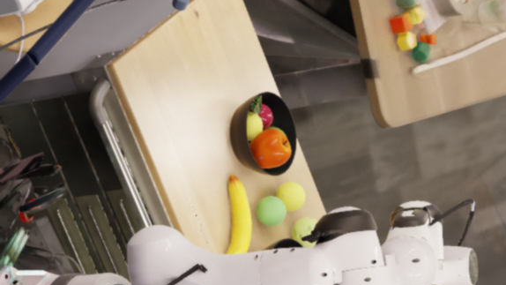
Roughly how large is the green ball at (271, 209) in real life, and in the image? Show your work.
Actual size ≈ 6.0 cm
Opposite edges: (271, 195), (271, 225)
Size in the image = 225 − 195 = 30 px
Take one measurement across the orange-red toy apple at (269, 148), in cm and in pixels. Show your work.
Actual size ≈ 7.7 cm
Opposite edges: (253, 157), (288, 140)
Size in the image = √((288 − 253)² + (157 − 140)²) = 39 px
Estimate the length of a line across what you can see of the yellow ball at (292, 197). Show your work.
Actual size ≈ 6.0 cm
Opposite edges: (283, 183), (300, 207)
Size in the image = √((300 − 283)² + (207 − 183)²) = 29 px
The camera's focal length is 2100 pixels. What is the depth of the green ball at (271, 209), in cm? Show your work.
Depth = focal length × actual size ÷ size in the image = 2100 × 6.0 ÷ 30 = 420.0 cm
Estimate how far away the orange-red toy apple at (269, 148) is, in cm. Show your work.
Depth = focal length × actual size ÷ size in the image = 2100 × 7.7 ÷ 39 = 414.6 cm
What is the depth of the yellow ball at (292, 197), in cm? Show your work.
Depth = focal length × actual size ÷ size in the image = 2100 × 6.0 ÷ 29 = 434.5 cm
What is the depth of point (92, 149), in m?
4.056
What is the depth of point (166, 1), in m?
4.247
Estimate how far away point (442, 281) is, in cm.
395.6
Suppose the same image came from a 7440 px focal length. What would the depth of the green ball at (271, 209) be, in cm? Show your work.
Depth = focal length × actual size ÷ size in the image = 7440 × 6.0 ÷ 30 = 1488.0 cm
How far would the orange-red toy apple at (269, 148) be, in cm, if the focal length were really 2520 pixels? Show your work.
Depth = focal length × actual size ÷ size in the image = 2520 × 7.7 ÷ 39 = 497.5 cm
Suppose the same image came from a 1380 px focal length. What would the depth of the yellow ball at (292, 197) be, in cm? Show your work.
Depth = focal length × actual size ÷ size in the image = 1380 × 6.0 ÷ 29 = 285.5 cm
